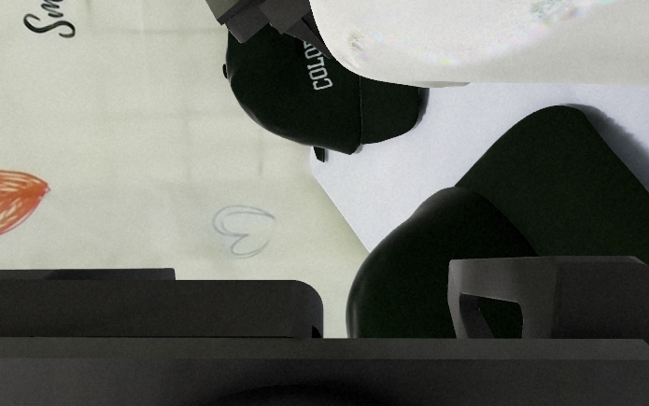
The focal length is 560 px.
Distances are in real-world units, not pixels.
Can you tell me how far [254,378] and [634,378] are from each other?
0.053 m

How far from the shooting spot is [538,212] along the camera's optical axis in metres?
0.327

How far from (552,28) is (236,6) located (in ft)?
0.918

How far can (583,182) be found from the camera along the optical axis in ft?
0.970

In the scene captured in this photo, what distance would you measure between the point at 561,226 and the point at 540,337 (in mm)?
217

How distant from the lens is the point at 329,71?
512 mm

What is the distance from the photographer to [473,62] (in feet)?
0.623

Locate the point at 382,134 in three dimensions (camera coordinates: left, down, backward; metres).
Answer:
(-0.054, -0.063, -0.519)

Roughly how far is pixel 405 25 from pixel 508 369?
5.31 inches

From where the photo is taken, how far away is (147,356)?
80 millimetres

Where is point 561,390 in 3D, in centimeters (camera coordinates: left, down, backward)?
(-3.3, 2.6, -8.0)

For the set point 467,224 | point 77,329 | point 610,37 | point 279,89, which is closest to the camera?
point 77,329

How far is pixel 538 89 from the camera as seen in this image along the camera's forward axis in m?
0.343

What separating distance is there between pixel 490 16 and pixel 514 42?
12 millimetres

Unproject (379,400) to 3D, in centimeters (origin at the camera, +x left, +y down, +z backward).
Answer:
(-0.8, 2.8, -8.1)

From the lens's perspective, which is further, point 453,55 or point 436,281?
point 436,281

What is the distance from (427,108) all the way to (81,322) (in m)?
0.393

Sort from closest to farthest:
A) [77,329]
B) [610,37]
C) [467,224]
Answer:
[77,329] < [610,37] < [467,224]

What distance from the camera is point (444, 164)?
17.70 inches

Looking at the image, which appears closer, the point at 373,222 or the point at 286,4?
the point at 286,4

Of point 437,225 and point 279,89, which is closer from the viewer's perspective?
point 437,225

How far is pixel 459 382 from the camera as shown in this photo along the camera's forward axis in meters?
0.080

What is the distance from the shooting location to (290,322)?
3.52 inches
